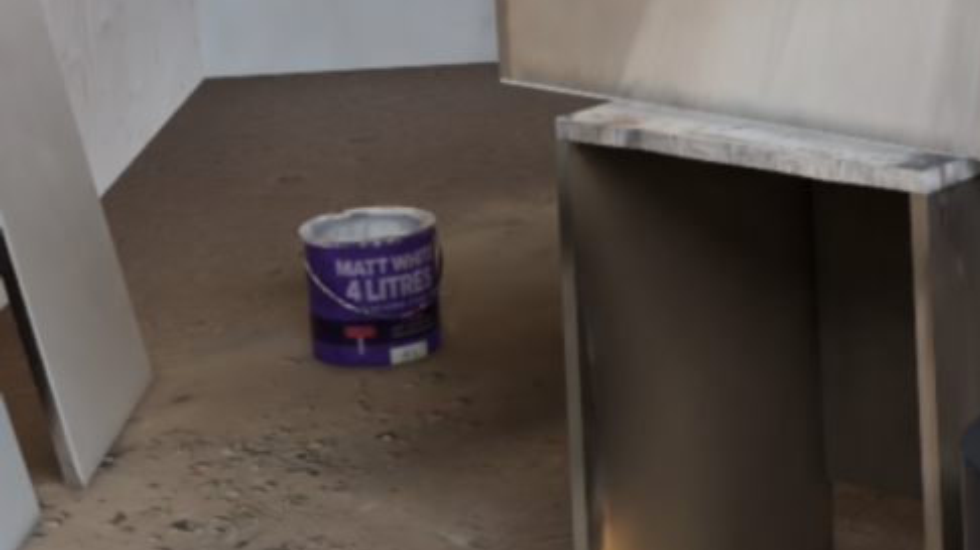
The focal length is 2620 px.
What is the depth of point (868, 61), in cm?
215.5
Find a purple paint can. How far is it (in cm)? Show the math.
Location: (388, 303)
Edge pixels: (306, 288), (439, 285)
Size in the image = √((439 - 306)² + (288 - 285)²) = 133 px
Physical size ≈ 17.5 cm
Distance = focal length × physical size / size in the image = 2620 × 17.5 / 133 = 344.7 cm
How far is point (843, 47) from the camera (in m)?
2.173
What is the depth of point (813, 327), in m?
2.636
